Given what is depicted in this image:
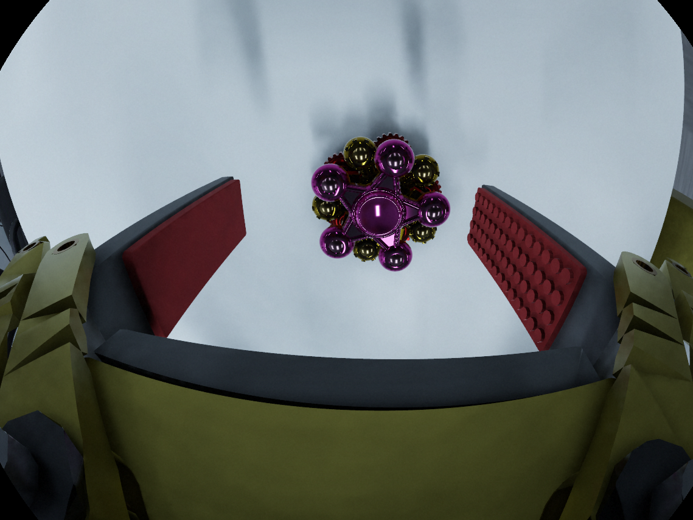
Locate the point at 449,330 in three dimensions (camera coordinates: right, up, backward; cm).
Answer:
(9.3, -6.3, -23.4)

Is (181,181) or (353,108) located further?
(181,181)

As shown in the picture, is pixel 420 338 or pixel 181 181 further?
pixel 420 338

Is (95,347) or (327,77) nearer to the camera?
(95,347)

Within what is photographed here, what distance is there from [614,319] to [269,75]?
0.600ft

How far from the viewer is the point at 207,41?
4.78 inches

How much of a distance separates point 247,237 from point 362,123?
11.2 centimetres

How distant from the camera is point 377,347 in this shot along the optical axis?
249 mm

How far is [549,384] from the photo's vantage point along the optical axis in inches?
0.77

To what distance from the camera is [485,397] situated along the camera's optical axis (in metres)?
0.02

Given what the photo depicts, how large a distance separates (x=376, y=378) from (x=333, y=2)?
18.1 centimetres

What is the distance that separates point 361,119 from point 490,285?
0.16 metres

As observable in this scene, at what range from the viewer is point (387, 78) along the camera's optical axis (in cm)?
13.5

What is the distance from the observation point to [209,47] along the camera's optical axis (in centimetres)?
12.4

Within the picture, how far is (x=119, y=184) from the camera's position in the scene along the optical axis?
0.17 meters

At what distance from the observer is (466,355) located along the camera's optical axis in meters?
0.25

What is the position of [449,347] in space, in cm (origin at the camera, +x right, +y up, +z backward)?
(9.9, -8.4, -24.6)

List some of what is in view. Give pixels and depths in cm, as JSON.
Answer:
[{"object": "purple fidget spinner", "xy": [370, 218], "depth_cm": 14.0}]
